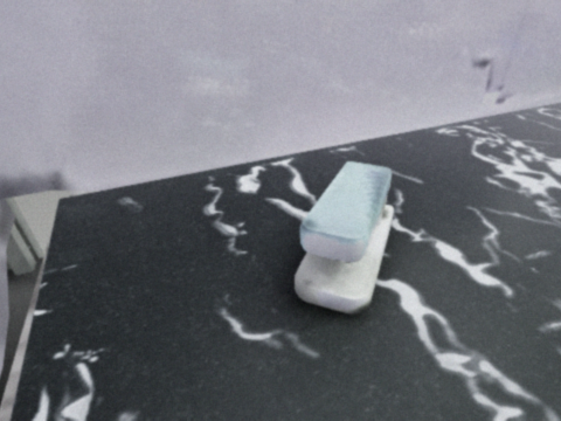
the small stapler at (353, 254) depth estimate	10 centimeters
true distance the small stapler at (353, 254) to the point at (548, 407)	7 centimeters
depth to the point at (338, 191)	12 centimeters
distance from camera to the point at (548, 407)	8 centimeters
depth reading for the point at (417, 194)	18 centimeters
